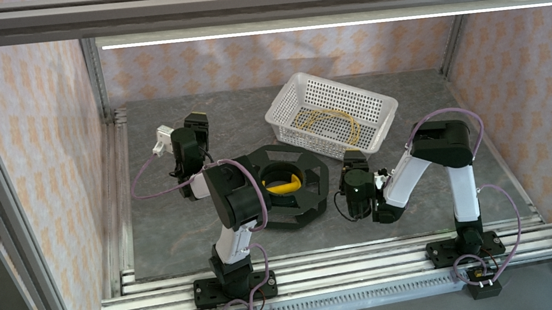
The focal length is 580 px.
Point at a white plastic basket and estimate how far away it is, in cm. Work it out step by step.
Location: (300, 94)
Opposite edges: (272, 102), (386, 134)
Size in pixels = √((386 - 272)² + (134 - 102)²) = 118 px
Physical size ≈ 35.7 cm
Depth = focal length · physical size / size in pixels = 580 · 35.7 / 118 = 175.5 cm
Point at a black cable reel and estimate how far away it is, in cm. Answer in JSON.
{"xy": [298, 172], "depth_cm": 162.3}
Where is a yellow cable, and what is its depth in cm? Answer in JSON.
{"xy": [349, 116], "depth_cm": 182.1}
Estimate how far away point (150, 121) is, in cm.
184.4
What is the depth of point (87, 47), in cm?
171.5
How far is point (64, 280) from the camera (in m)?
1.025
